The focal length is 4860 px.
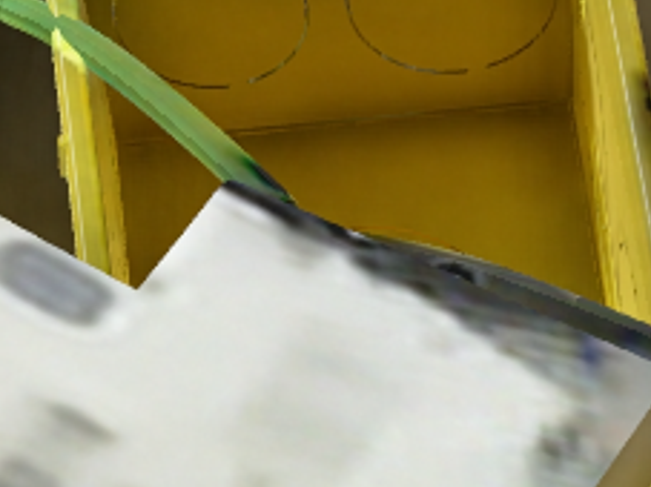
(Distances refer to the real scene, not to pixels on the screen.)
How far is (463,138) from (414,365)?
0.299ft

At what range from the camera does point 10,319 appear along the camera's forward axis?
1.527ft

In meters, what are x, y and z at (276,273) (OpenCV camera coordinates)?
(-0.005, 0.003, 0.470)

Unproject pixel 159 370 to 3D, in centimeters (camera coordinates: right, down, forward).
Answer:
(-1.6, 1.2, 46.2)

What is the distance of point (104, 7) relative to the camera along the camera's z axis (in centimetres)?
53.2

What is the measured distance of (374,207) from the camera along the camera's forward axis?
545 millimetres

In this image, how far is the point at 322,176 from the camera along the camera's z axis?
54.8 cm

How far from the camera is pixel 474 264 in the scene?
0.47 metres

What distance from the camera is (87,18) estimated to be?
0.53 m

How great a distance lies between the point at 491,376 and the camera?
463mm

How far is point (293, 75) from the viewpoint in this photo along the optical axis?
1.788 ft

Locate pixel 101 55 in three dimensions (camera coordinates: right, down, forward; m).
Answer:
(-0.023, -0.019, 0.499)

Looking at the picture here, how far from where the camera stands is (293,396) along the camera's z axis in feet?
1.51
